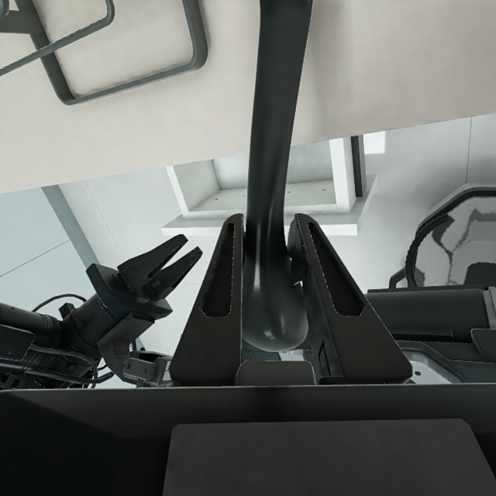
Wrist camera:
**Question:** From the tips of the fingers, how far is it to the dark grey dish rack at x=11, y=18? Round it.
**Answer:** About 18 centimeters

